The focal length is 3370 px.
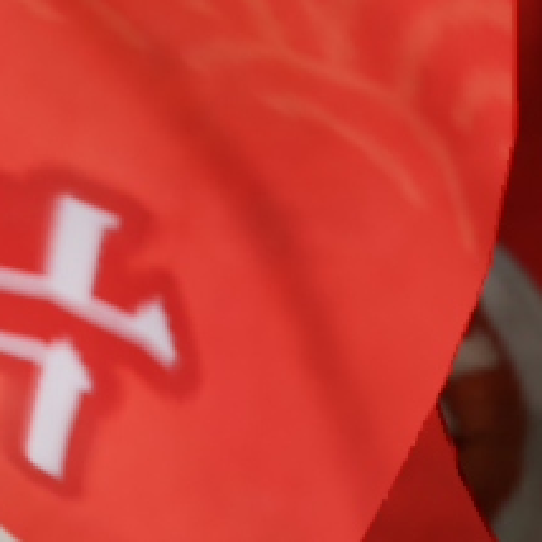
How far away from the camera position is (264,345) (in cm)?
28.2

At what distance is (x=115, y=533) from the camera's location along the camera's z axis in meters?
0.301

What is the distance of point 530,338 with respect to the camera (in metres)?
0.366

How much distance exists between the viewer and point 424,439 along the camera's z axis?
0.312 meters

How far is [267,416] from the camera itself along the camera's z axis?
0.925ft

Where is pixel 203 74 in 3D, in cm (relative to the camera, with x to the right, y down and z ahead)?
(-0.5, -1.6, 27.1)

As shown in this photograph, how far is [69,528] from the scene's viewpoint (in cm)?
30.5

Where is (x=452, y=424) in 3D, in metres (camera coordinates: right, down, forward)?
(0.020, 0.017, 0.373)

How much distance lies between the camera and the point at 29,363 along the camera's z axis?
0.300 meters

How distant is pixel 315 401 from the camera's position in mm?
275

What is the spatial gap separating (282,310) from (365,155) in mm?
23

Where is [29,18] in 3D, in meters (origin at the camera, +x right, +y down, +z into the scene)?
(-0.020, -0.021, 0.278)

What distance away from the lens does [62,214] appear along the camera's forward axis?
294 millimetres
